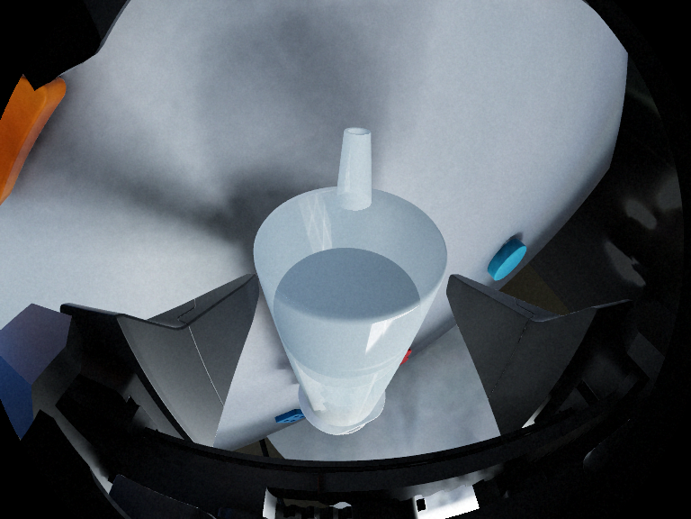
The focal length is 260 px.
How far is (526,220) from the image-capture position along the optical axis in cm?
22.6

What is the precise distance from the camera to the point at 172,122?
0.211ft

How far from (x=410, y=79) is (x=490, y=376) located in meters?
0.121

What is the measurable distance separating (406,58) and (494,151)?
0.092 meters

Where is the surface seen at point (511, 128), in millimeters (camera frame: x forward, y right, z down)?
(126, 107, -84)

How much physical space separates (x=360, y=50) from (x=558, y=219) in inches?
14.49

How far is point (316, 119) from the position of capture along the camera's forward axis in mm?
87

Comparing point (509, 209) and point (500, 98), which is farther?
point (509, 209)

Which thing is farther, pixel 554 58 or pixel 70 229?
pixel 554 58

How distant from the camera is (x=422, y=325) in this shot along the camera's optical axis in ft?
0.963

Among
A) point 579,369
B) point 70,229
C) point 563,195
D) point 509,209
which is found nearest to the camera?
point 579,369

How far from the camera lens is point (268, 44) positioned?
0.060 meters

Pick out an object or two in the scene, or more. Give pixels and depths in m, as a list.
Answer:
- blue round block (510, 257): 0.234 m
- syringe (330, 312): 0.064 m

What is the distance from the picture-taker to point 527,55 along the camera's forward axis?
0.291 feet

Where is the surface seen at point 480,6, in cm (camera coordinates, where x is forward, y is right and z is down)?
(6.4, 6.2, -11.6)

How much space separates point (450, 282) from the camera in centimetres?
10.9

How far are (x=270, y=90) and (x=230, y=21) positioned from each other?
0.030 m

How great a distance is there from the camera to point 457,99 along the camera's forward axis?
0.330 ft
